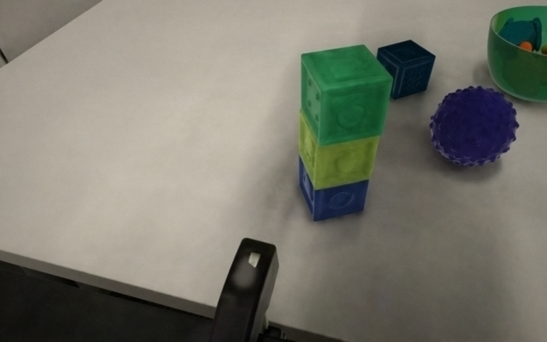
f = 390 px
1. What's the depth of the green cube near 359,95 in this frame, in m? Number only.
0.284
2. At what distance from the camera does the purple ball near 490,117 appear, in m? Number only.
0.375
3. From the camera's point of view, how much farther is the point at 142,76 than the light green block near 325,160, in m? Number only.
0.280
